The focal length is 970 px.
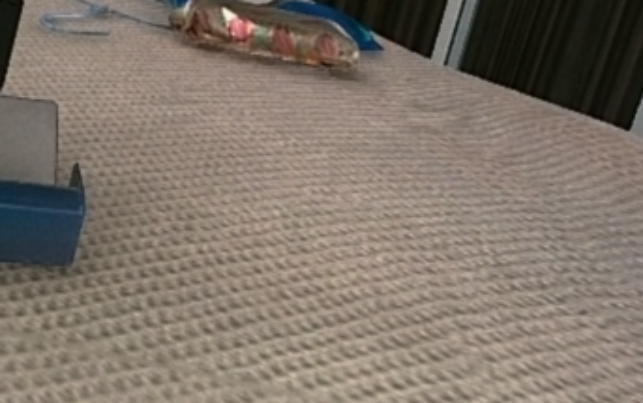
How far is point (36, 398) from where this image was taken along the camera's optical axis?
36.7cm

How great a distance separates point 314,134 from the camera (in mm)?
714

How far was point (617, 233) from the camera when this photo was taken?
2.241 feet

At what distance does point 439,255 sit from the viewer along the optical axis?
0.58m

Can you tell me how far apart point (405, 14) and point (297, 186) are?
0.92 metres

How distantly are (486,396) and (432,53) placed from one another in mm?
1068

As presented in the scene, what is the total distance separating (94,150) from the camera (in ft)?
1.93

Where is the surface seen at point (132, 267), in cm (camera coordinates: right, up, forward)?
(-9.3, -3.3, 47.5)

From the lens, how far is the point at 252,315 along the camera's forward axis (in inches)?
18.29

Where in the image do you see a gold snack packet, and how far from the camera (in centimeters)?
(195,15), 83.9 centimeters

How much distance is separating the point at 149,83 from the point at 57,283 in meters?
0.31

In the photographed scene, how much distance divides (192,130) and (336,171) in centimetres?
10.2

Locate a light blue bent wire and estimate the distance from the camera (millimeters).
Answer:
(102, 10), 863 millimeters

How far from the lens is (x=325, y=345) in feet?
1.50

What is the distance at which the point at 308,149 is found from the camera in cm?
68.3

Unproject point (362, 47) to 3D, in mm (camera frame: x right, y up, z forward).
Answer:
(39, 148, 944)
